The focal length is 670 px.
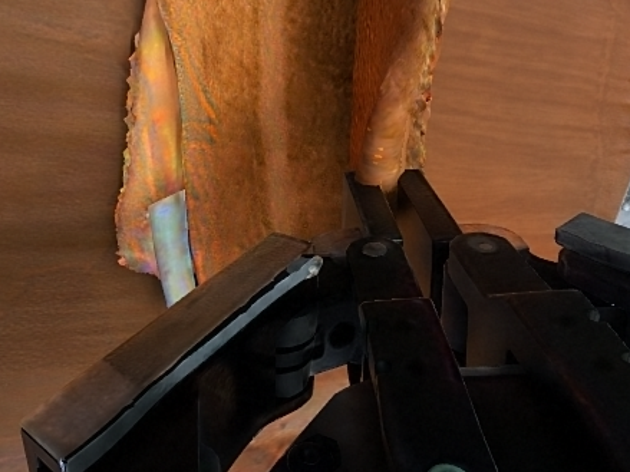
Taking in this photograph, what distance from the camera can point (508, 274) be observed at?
11.9 cm

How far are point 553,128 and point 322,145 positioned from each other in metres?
0.124

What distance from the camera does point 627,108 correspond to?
1.054ft

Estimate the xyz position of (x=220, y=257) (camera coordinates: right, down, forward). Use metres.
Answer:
(-0.033, 0.007, 0.225)

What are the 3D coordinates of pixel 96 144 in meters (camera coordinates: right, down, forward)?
(-0.066, -0.028, 0.194)

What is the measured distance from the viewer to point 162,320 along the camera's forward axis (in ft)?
0.324

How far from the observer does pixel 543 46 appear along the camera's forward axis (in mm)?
277

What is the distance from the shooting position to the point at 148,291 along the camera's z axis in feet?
0.738

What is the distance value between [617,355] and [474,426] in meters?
0.025

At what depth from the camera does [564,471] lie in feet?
0.276

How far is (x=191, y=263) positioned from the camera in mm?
224

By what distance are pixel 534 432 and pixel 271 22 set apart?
0.483 feet

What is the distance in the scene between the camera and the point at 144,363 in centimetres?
9.1

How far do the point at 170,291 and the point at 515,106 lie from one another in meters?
0.160
